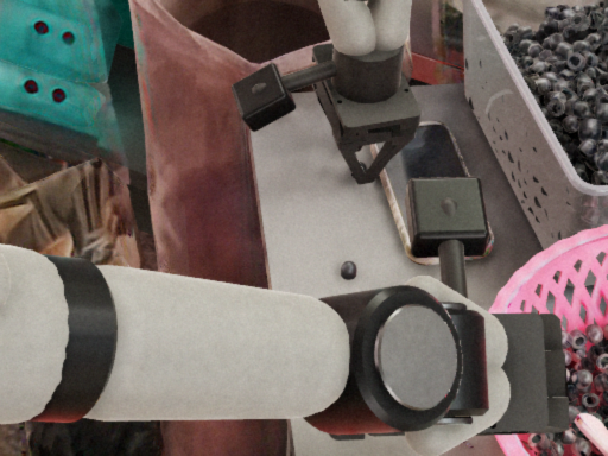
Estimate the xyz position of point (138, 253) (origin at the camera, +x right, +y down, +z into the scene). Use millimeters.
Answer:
(-233, 36, 2144)

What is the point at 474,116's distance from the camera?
1388 mm

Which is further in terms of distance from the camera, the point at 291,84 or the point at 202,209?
the point at 202,209

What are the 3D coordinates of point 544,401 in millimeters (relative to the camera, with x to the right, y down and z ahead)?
(132, 96, 836)

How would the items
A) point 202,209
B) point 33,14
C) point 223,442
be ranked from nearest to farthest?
point 202,209 → point 223,442 → point 33,14

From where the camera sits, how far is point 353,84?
1220 millimetres

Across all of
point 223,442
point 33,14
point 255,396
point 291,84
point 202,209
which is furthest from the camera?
point 33,14

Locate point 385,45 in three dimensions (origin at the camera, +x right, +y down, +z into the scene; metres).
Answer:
(0.064, -0.144, 1.202)

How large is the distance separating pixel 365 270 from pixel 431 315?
0.59 metres

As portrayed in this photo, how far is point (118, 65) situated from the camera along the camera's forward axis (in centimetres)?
227.6

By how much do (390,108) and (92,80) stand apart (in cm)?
101.1

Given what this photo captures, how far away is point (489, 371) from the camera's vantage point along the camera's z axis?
2.519 ft

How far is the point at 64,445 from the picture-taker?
1.93 meters

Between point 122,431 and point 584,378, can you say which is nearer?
point 584,378

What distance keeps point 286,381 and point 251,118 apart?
61.3 centimetres

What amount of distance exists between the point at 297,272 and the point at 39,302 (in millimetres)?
708

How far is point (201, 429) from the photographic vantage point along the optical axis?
5.991 ft

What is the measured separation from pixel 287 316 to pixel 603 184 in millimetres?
597

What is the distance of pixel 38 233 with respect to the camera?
2036 millimetres

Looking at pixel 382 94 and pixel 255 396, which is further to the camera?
pixel 382 94

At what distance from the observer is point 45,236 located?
2.03 meters

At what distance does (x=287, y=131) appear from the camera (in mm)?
1367

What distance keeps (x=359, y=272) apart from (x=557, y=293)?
177mm
